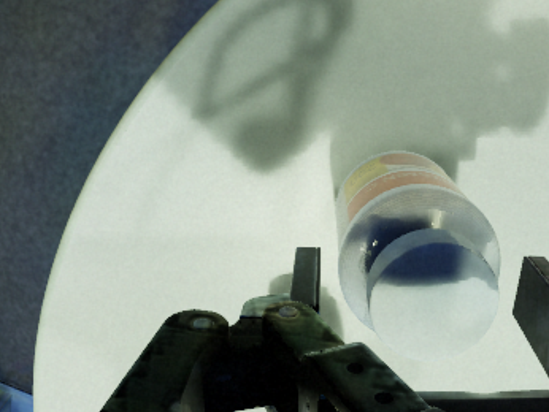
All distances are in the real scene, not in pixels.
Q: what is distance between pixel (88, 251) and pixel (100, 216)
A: approx. 2.0 centimetres
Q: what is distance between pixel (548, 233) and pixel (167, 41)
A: approx. 116.0 centimetres
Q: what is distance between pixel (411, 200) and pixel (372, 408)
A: approx. 9.8 centimetres
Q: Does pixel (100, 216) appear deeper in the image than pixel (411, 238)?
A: yes
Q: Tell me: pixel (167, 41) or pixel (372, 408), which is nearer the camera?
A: pixel (372, 408)
